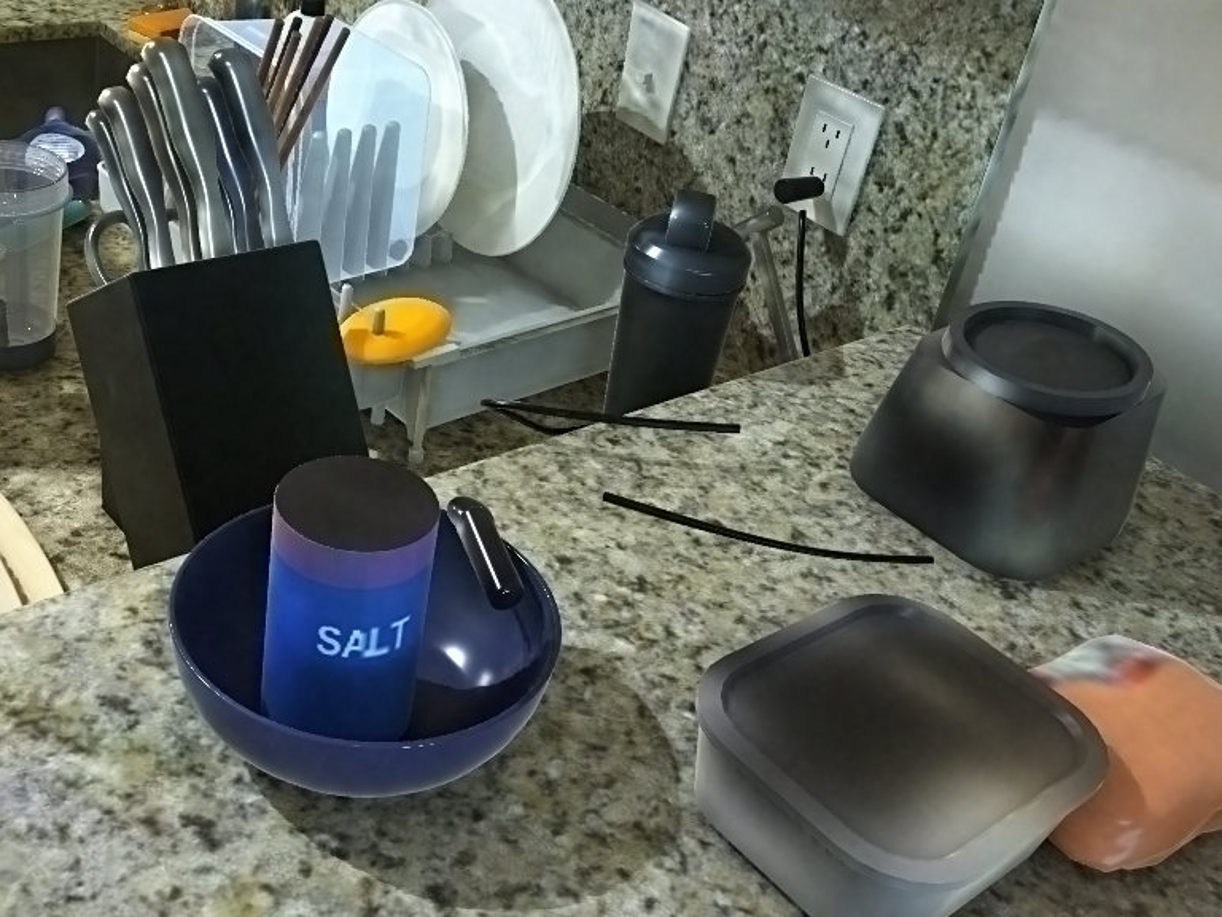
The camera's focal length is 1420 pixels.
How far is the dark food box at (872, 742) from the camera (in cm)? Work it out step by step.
Actual size ≈ 14.3 cm
Opposite edges: (766, 636), (1003, 874)
Size in pixels = sqrt((1003 - 766)^2 + (874 - 636)^2) = 336 px
Depth = focal length * actual size / size in pixels = 1420 * 14.3 / 336 = 60.4 cm
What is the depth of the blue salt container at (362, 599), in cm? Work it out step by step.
Actual size ≈ 6.9 cm
Opposite edges: (269, 586), (426, 608)
Size in pixels = sqrt((426 - 269)^2 + (608 - 586)^2) = 159 px
Depth = focal length * actual size / size in pixels = 1420 * 6.9 / 159 = 61.6 cm
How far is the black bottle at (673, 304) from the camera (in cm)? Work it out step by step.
Actual size ≈ 8.2 cm
Opposite edges: (620, 298), (733, 312)
Size in pixels = sqrt((733 - 620)^2 + (312 - 298)^2) = 114 px
Depth = focal length * actual size / size in pixels = 1420 * 8.2 / 114 = 102.1 cm
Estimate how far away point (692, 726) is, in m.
0.706
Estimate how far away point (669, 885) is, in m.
0.619
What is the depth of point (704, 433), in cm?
94.7
